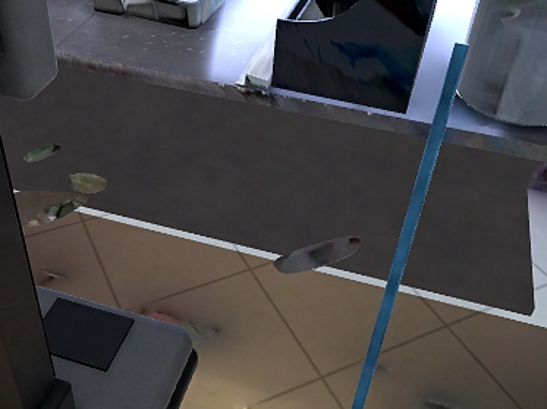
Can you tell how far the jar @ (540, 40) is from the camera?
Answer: roughly 956 millimetres
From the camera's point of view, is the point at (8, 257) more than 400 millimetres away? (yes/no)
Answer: yes
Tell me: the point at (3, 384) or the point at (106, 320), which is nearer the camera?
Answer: the point at (3, 384)
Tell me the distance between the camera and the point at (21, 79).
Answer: roughly 836 millimetres
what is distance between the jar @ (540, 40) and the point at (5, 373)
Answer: roughly 984 millimetres
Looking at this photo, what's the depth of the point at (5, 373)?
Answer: roughly 1058 millimetres
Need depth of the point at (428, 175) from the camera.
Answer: roughly 1034 millimetres
